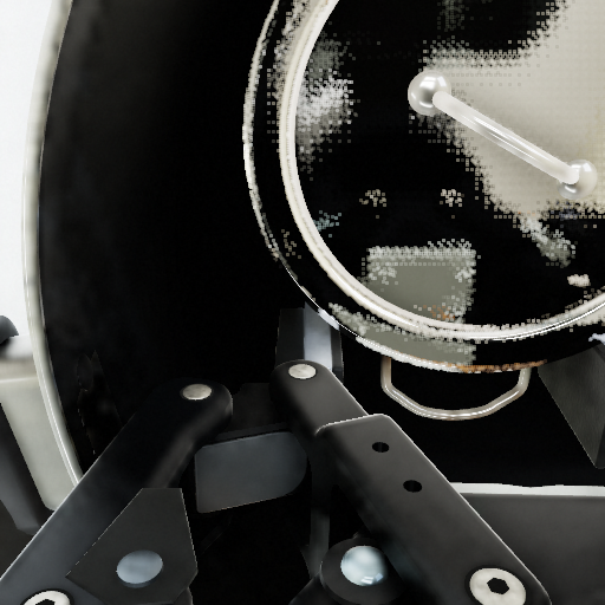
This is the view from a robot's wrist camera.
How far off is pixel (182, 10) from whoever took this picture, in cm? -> 15.3 cm
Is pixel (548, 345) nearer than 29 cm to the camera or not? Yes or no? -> yes
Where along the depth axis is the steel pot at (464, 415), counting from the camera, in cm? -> 16.0 cm
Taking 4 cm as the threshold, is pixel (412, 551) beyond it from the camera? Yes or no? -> yes
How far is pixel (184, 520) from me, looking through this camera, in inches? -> 3.5 in
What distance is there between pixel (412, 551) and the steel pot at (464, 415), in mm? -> 85 mm
